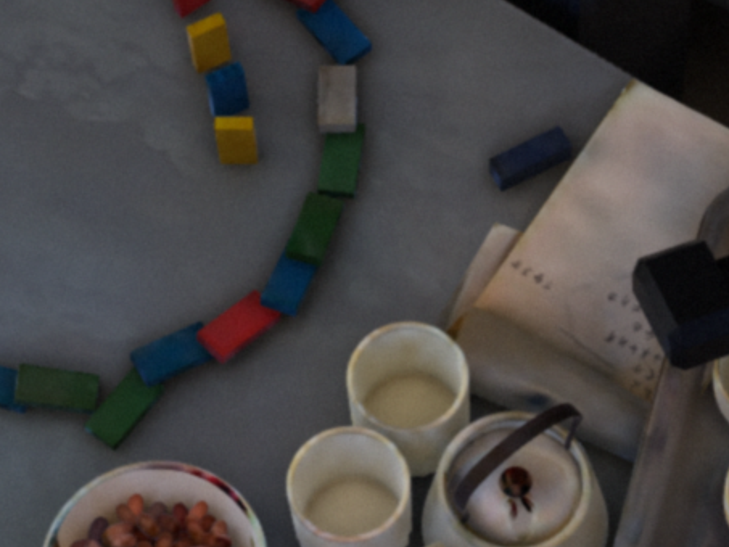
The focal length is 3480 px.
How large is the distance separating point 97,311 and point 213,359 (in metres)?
0.071

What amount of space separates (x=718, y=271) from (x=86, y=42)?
0.435 metres

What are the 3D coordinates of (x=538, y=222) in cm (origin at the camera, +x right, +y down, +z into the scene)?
(9.6, -2.8, 192.7)

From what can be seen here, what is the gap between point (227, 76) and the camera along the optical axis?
6.329ft

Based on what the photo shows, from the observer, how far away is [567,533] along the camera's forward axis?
178.7cm

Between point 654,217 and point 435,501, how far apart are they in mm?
226

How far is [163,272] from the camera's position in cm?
193.0

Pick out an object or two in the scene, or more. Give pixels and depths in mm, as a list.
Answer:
- white cup (337, 501): 1864 mm
- dark block (504, 171): 1929 mm
- reddish-brown legumes (140, 525): 1824 mm
- teapot (453, 542): 1803 mm
- red block (245, 319): 1903 mm
- green block (345, 143): 1949 mm

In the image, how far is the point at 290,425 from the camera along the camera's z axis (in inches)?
74.39

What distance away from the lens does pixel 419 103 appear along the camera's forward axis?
196.7cm

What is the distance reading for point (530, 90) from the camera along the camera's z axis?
196.7 cm

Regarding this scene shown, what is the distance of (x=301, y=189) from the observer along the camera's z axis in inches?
76.69

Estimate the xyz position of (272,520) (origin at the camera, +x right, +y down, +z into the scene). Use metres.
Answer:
(-0.049, 0.132, 1.867)

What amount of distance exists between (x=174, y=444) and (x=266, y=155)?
180 millimetres

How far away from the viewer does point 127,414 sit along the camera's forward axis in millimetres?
1887

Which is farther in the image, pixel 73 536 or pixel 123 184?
pixel 123 184
